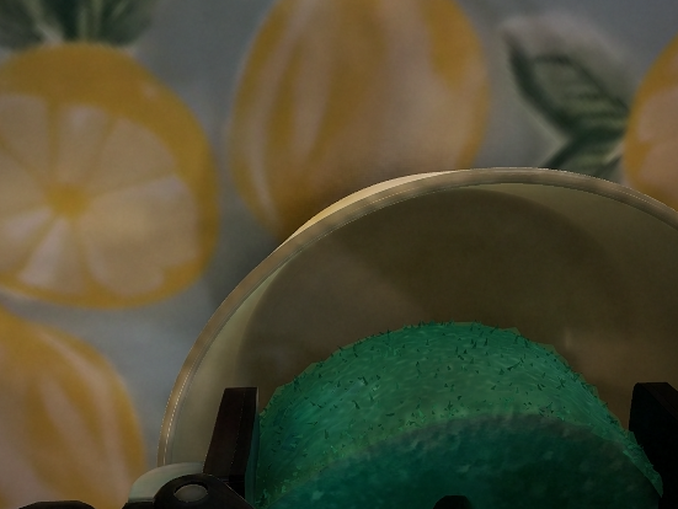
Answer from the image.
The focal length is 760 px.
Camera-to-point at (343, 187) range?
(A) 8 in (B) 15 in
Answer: (A) 8 in
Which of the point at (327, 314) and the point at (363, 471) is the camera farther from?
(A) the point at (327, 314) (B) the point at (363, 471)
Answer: (A) the point at (327, 314)
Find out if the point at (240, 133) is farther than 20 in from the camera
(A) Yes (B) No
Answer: (B) No
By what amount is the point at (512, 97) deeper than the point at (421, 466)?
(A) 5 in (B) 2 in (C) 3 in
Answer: (C) 3 in
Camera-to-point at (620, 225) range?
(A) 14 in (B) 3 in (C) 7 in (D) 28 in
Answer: (C) 7 in
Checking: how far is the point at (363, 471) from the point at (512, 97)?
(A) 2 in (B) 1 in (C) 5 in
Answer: (C) 5 in
